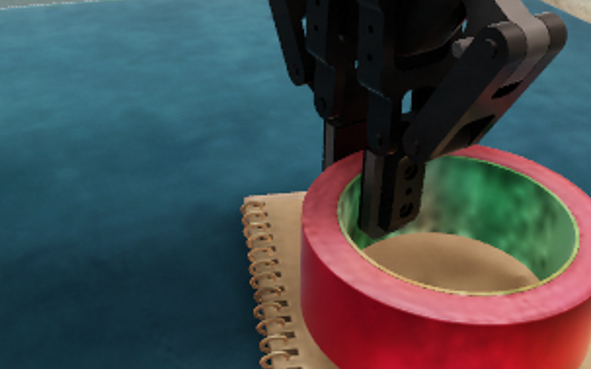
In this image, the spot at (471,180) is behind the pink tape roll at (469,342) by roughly 7.5 cm.
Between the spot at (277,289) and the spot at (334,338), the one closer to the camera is the spot at (334,338).
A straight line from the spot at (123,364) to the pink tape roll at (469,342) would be 12.4 cm long.
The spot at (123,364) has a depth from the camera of 25.7 cm.
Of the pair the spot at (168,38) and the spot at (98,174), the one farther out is the spot at (168,38).
